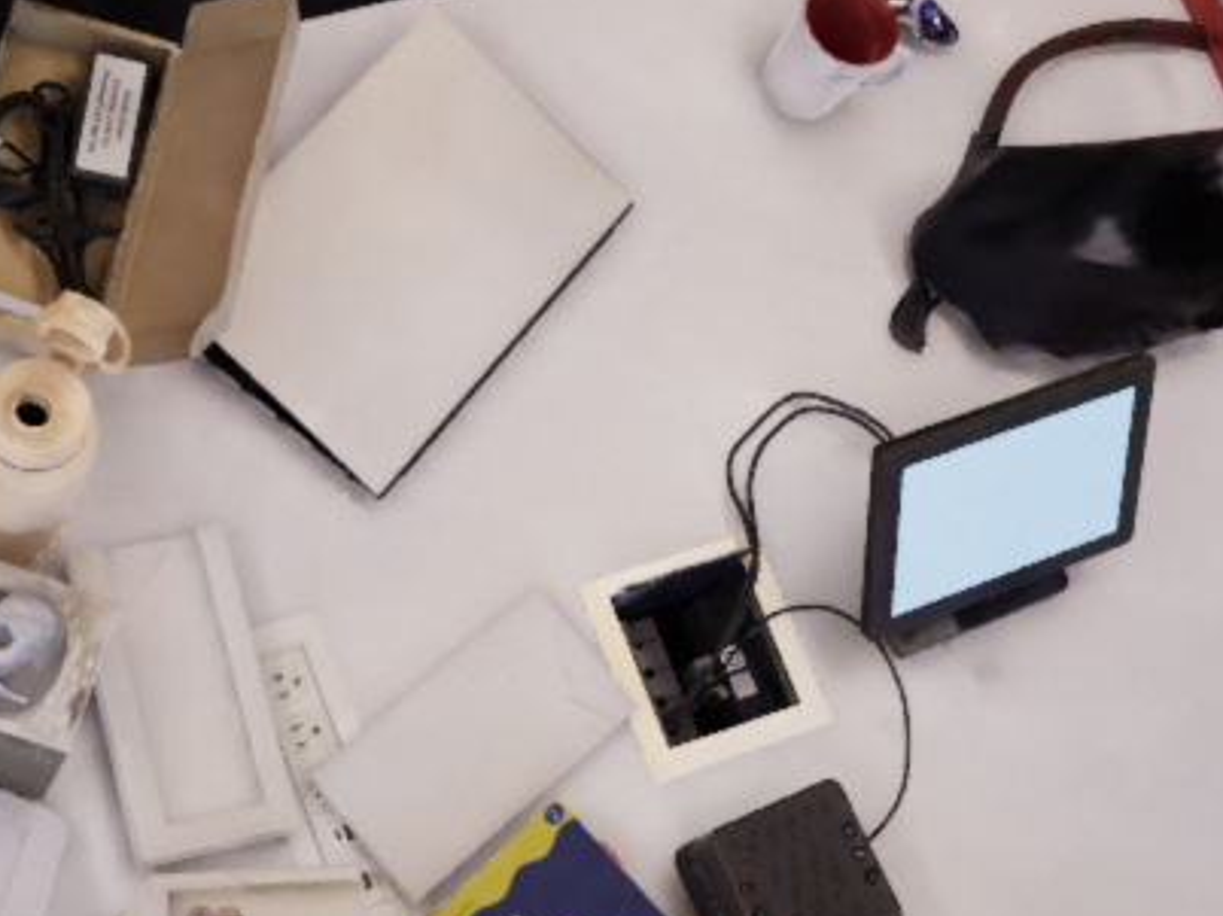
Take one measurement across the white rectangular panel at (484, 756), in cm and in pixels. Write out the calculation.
Actual span ~ 11.6 cm
Opposite edges: (421, 682), (526, 805)
Span in the image = sqrt((526 - 421)**2 + (805 - 682)**2) = 162 px
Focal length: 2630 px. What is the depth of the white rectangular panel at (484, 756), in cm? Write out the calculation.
Distance from the camera = focal length * actual span / span in the image = 2630 * 11.6 / 162 = 188.3 cm
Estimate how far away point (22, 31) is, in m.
2.01
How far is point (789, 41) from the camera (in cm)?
215.3
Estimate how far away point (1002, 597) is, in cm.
206.6
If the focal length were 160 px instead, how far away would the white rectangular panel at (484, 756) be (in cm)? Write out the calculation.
Distance from the camera = focal length * actual span / span in the image = 160 * 11.6 / 162 = 11.5 cm
